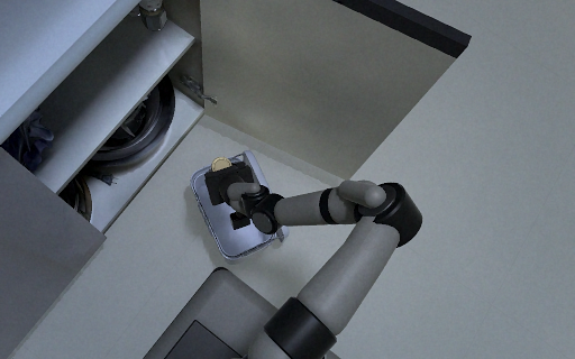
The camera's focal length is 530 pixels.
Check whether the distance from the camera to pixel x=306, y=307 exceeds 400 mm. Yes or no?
yes
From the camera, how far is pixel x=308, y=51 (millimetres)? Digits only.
952
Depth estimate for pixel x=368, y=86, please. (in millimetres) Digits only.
974
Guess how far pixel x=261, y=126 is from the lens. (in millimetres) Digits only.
1358
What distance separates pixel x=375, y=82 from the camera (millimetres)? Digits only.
952
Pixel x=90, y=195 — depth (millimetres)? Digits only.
1294
